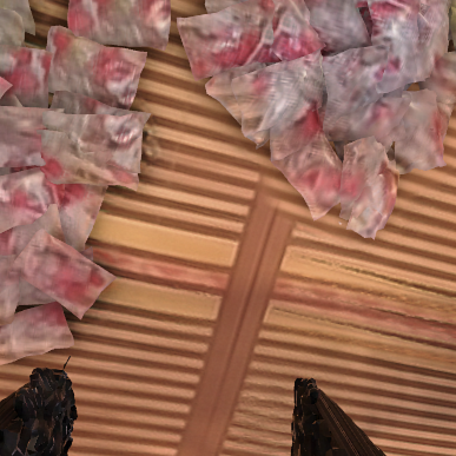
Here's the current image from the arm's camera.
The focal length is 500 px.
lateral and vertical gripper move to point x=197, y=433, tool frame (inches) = left: 0.2, down: 6.5
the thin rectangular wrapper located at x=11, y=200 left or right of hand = left
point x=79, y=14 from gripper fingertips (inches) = 7.1
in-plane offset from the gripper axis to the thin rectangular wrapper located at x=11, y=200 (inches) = left: 3.3, down: 0.6
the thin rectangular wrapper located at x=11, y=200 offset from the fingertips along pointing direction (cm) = 13.1
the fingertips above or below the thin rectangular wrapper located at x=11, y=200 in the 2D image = below
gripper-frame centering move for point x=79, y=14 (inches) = left: 2.1, up: 2.4
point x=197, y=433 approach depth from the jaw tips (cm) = 14.5
